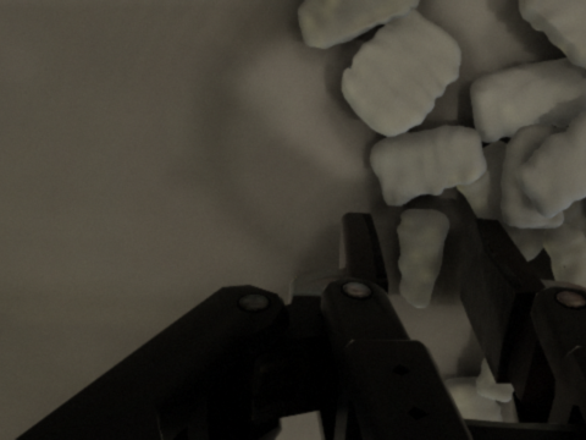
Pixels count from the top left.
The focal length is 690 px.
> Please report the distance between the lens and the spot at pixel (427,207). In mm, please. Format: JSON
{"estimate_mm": 176}
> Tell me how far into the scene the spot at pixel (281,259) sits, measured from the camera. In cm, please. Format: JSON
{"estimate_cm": 18.2}
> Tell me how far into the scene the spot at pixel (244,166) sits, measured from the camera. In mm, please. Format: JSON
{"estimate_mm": 172}
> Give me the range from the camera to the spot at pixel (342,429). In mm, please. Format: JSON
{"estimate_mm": 102}
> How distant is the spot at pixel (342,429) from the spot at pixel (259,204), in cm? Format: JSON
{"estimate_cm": 8.3}
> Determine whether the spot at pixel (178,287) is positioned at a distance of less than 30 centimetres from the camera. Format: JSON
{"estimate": true}
